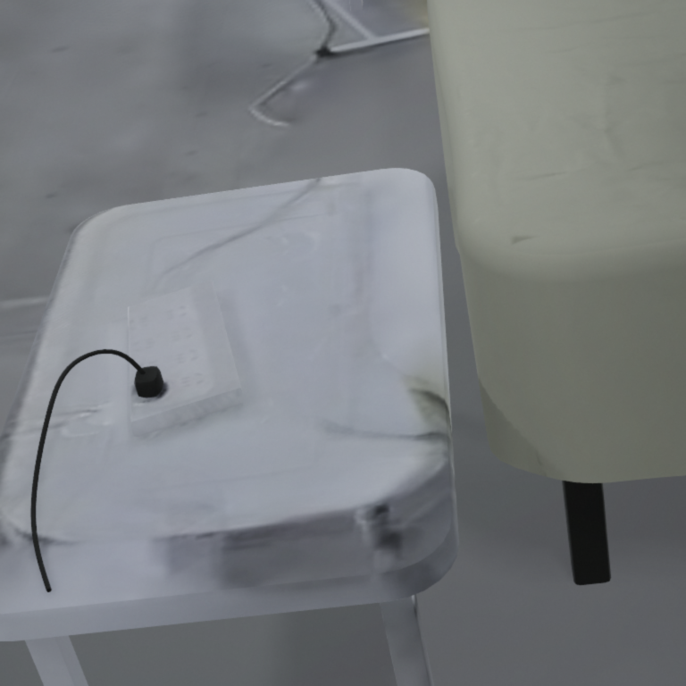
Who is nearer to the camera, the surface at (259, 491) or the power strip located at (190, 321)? The nearer one is the surface at (259, 491).
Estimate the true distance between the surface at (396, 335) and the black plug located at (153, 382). About 0.24 m apart.
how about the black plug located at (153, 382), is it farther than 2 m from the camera No.
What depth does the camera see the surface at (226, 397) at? The camera is 1.34 m from the surface at (226, 397).
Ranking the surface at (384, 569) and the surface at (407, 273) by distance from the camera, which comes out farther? The surface at (407, 273) is further away.
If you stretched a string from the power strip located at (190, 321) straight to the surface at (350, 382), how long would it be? Estimated: 0.20 m.
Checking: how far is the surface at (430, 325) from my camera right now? It's about 1.41 m away.
